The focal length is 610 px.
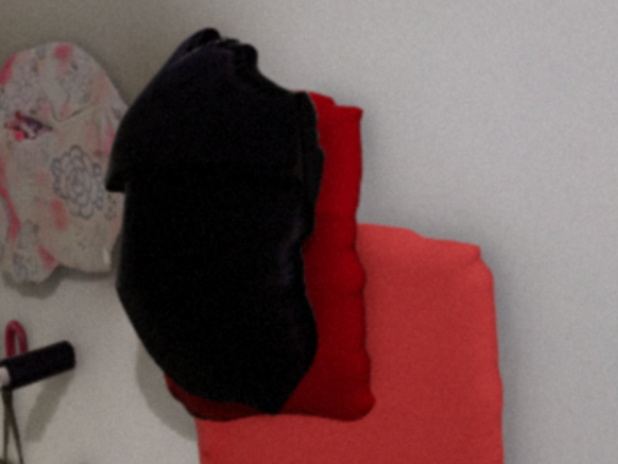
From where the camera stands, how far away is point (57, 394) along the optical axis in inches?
19.80

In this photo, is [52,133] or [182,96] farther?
[52,133]

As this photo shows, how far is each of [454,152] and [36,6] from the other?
37.2 cm

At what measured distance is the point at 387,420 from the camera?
0.29m

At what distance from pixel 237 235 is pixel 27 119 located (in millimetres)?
285

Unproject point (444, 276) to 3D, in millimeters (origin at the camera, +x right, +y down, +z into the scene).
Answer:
(54, 16, 265)

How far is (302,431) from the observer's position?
311 mm

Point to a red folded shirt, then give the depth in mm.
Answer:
[327,258], 279 mm

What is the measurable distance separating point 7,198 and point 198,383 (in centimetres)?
27.1

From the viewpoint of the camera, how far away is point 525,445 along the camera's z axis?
0.28 meters

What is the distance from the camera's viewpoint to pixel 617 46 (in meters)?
0.23

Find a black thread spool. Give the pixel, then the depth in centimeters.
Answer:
(32, 364), 44.7 centimeters

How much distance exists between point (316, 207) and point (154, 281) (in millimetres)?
87

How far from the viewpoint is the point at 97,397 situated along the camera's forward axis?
469 mm

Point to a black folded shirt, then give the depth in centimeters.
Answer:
[228,193], 28.0 centimeters

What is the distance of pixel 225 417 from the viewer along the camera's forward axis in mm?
342

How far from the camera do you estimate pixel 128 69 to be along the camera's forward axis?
15.80 inches

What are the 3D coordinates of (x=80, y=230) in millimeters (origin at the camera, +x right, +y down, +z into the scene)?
(-171, -2, 442)
